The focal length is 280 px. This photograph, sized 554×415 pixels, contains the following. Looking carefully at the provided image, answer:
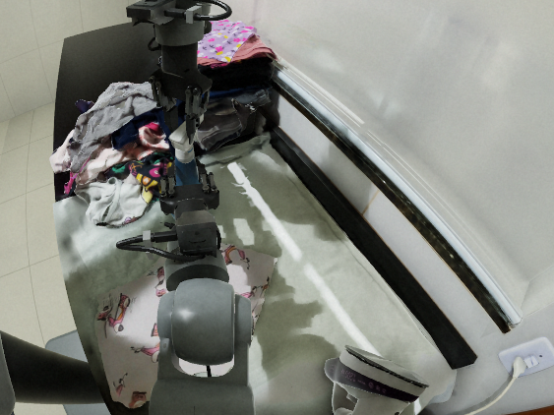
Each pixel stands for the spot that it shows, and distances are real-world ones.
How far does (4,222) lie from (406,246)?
219.4 cm

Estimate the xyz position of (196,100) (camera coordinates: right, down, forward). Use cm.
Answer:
(-10.9, -14.2, 34.3)

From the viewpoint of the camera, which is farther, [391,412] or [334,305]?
[334,305]

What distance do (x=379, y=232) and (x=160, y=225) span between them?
1.545 ft

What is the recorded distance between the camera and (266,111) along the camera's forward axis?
0.757 metres

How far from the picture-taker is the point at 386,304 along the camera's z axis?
0.550 m

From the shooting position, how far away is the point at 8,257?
44.03 inches

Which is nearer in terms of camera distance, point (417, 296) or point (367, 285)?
point (417, 296)

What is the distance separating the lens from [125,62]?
982mm

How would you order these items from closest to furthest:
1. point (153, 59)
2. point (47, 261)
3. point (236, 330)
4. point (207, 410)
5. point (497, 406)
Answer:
point (207, 410) < point (236, 330) < point (497, 406) < point (153, 59) < point (47, 261)

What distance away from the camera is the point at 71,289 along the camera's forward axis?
1.432ft

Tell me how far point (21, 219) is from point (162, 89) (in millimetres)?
1796

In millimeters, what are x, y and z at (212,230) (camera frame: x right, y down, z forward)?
(-67, 24, 282)

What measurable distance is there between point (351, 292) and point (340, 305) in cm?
3.9

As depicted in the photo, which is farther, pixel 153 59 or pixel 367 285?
pixel 153 59

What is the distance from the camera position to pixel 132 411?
342 millimetres

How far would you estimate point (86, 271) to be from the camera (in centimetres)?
46.7

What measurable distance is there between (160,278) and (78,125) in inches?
16.38

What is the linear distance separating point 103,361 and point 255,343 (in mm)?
281

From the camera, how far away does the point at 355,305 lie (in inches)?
21.41

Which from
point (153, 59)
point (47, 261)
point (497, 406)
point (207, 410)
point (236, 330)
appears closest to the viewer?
point (207, 410)

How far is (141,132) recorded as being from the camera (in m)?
0.561

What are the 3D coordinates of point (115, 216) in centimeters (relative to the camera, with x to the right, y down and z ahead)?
(-34.6, 2.5, 52.9)
